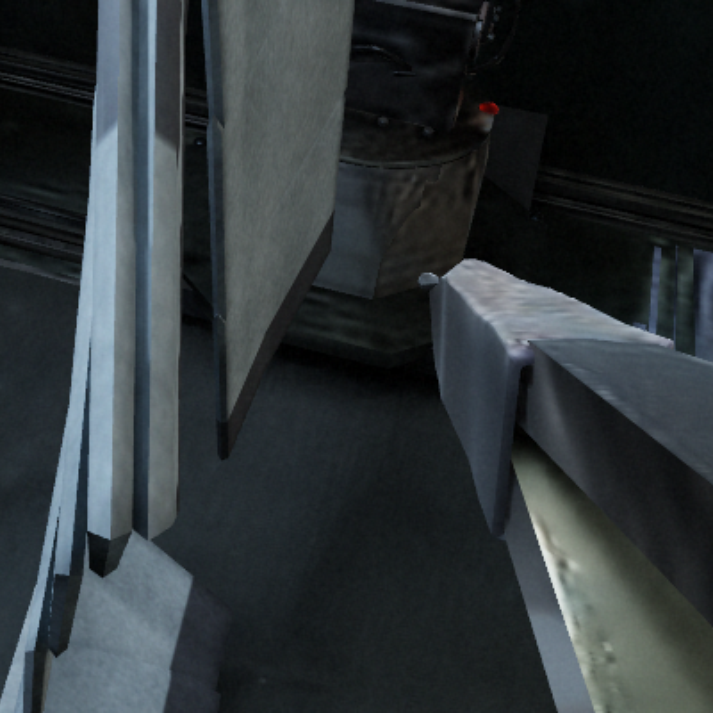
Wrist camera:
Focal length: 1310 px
(1) teleop check: sideways distance from claw to the point at <475, 688> (mm)?
Solution: right: 114 millimeters
(2) What is the remaining forward travel for the fingers to reach the point at <186, 669> (mm)?
Solution: 174 millimeters
(3) How far are the fingers' ends from the point at <191, 475> (mm)?
Solution: 432 millimeters
